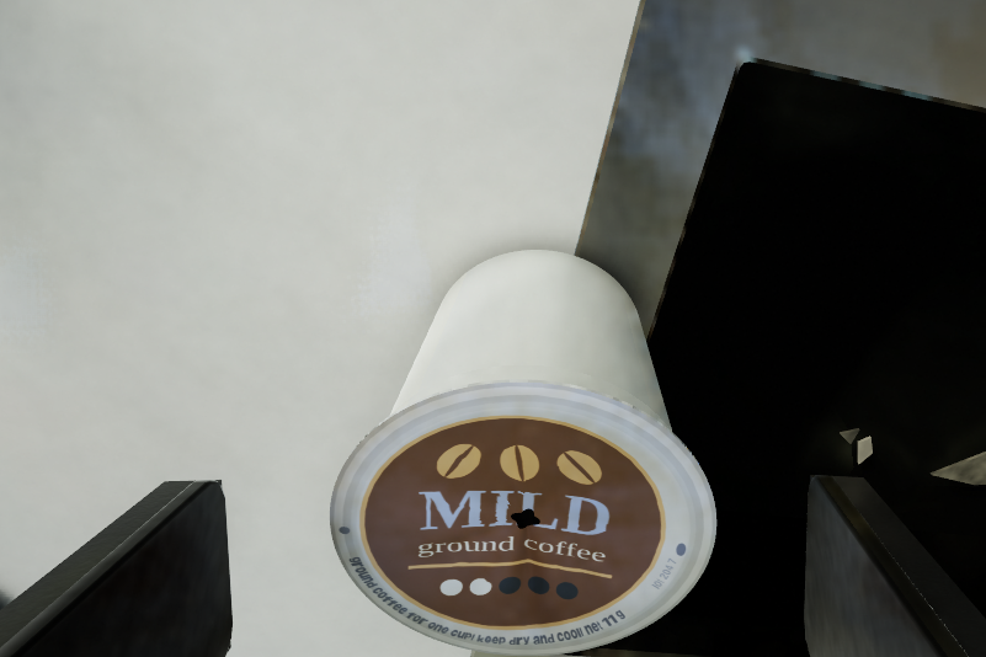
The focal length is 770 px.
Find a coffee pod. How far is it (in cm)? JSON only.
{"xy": [513, 443], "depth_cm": 9.5}
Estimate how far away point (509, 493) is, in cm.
10.0
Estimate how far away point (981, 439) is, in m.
0.321
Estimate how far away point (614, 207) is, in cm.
12.9
